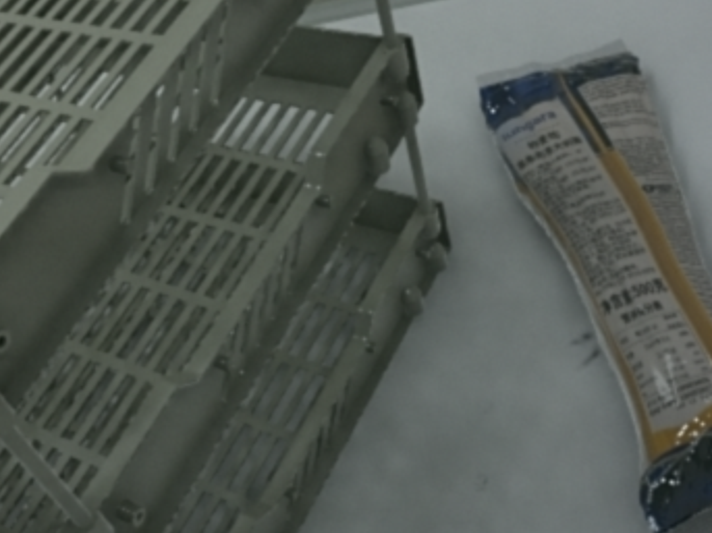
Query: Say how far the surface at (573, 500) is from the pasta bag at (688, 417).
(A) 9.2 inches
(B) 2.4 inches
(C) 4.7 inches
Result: (B)
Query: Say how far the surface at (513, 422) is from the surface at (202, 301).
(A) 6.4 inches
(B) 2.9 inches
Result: (A)
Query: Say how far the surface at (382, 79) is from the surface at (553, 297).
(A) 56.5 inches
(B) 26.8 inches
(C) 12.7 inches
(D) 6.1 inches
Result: (D)
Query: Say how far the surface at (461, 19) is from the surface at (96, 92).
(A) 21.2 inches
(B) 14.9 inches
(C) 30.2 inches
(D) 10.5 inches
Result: (B)
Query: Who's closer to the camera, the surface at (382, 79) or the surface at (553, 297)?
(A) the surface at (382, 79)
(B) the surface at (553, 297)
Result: (A)
